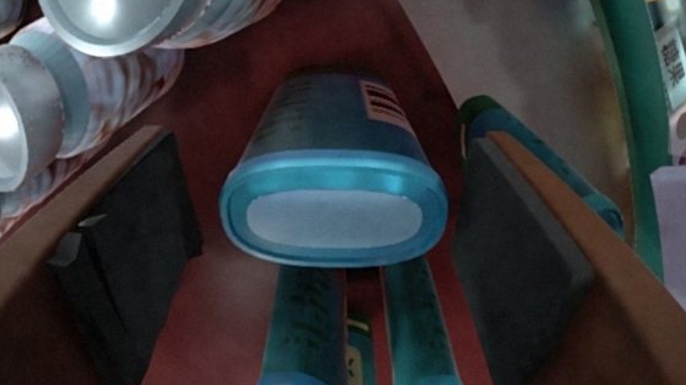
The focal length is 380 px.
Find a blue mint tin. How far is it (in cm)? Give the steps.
Position in the image: (350, 145)
Endpoints: (237, 165), (430, 165)
Size in pixels = 430 - 237 = 193 px
Physical size: about 3.3 cm
Depth = focal length * physical size / size in pixels = 380 * 3.3 / 193 = 6.5 cm
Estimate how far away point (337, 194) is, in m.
0.061
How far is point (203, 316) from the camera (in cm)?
19.0
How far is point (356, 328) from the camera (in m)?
0.171
